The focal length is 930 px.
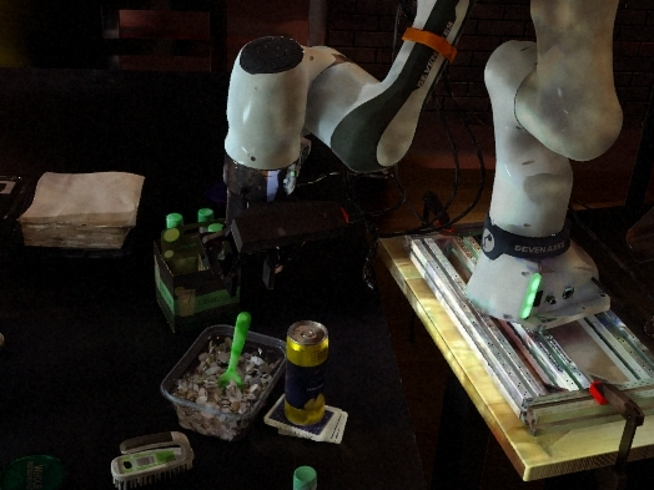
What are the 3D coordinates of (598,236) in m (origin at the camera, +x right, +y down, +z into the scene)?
(0.493, -0.016, 1.685)

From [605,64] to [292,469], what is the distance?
2.212 feet

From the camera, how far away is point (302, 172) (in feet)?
6.591

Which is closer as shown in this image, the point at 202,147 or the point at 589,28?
the point at 589,28

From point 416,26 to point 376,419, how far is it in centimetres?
59.2

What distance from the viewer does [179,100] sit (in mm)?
2307

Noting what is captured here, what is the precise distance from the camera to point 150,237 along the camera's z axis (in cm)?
174.8

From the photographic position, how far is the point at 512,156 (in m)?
1.317

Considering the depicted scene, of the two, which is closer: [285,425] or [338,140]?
[338,140]

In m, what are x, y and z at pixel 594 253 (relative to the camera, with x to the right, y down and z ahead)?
(0.471, 0.015, 1.631)

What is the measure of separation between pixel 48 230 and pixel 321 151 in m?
0.697

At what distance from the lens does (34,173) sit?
1.938 m

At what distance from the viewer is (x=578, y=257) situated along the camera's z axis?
4.586 ft

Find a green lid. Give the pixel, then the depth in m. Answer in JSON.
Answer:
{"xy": [48, 469], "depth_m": 1.229}

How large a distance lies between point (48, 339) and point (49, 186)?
1.162 feet

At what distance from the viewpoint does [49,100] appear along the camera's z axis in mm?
2263

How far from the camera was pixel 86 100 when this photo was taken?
227.6 centimetres

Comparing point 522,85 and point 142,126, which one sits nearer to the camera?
point 522,85
